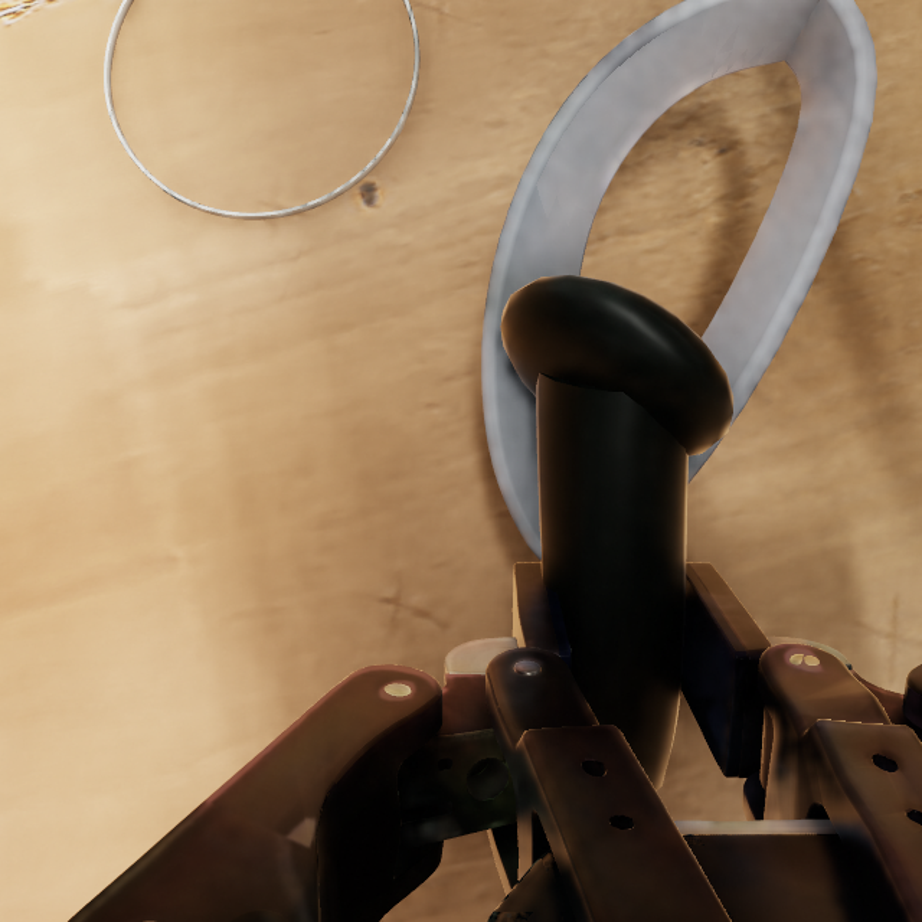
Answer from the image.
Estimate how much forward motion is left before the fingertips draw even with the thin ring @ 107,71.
90 mm
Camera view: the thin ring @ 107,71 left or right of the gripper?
left
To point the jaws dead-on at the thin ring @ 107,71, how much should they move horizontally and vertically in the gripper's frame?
left: 113 mm; up: 108 mm
